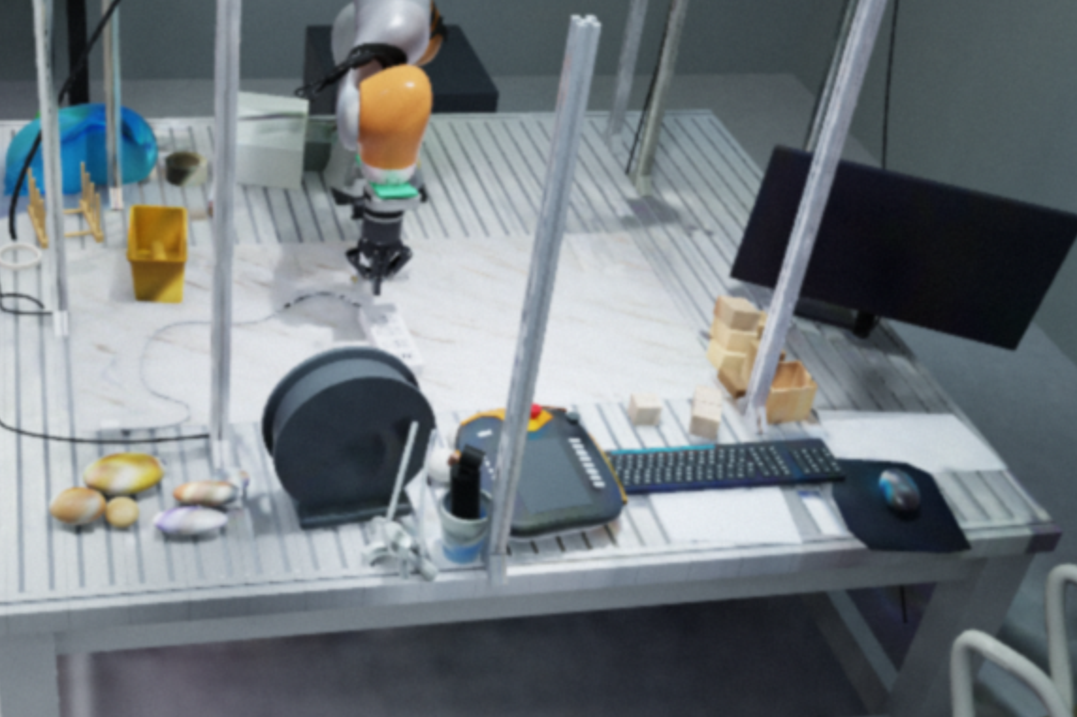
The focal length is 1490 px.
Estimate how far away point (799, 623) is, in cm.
340.0
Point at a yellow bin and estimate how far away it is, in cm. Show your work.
Pixel: (157, 232)
Edge pixels: (126, 254), (187, 254)
Size in pixels = 187 - 126 = 61 px
Physical size ≈ 12.1 cm
Distance from the camera = focal length · physical size / size in pixels = 1490 · 12.1 / 61 = 295.6 cm
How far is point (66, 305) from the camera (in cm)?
277.5
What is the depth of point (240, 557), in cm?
233.3
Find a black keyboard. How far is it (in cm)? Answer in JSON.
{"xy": [637, 477], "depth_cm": 253.0}
